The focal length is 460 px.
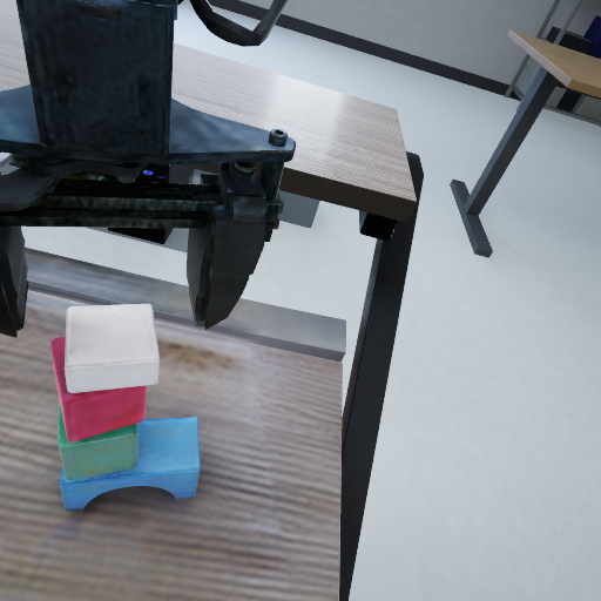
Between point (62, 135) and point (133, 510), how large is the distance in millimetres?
185

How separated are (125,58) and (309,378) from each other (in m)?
0.240

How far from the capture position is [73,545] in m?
0.205

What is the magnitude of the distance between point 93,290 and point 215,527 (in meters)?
0.173

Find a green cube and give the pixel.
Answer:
[107, 444]

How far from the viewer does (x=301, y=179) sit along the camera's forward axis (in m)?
0.236

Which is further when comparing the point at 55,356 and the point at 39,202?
the point at 55,356

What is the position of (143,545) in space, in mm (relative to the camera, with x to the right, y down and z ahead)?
(-73, 114, 212)

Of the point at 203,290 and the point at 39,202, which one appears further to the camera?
the point at 203,290

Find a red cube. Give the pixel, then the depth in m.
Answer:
(116,405), 0.174 m

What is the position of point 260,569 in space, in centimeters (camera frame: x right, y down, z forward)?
(-1.9, 12.8, 21.6)

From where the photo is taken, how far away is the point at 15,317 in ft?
0.447

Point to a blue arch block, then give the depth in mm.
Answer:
[160, 438], 219 mm

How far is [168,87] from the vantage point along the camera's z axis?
0.103m

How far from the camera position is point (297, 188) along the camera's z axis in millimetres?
240

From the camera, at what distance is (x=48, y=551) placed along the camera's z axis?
0.658ft

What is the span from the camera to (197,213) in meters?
0.139

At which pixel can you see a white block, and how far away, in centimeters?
[101, 340], 16.1 centimeters

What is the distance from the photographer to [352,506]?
266 mm

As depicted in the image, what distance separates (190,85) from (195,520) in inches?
9.79
